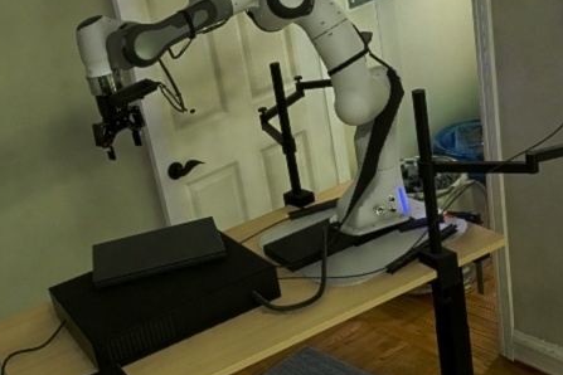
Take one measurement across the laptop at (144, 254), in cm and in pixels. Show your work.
Actual size ≈ 33.8 cm
Edge pixels: (93, 267), (220, 236)
Size in pixels = √((220 − 93)² + (267 − 236)²) = 131 px
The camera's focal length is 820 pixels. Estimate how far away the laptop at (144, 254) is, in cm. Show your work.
Depth = focal length × actual size ÷ size in pixels = 820 × 33.8 ÷ 131 = 211.6 cm
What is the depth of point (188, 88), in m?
2.986
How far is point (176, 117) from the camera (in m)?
2.990
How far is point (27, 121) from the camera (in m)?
2.807
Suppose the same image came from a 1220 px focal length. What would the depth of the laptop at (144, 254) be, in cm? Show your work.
Depth = focal length × actual size ÷ size in pixels = 1220 × 33.8 ÷ 131 = 314.8 cm
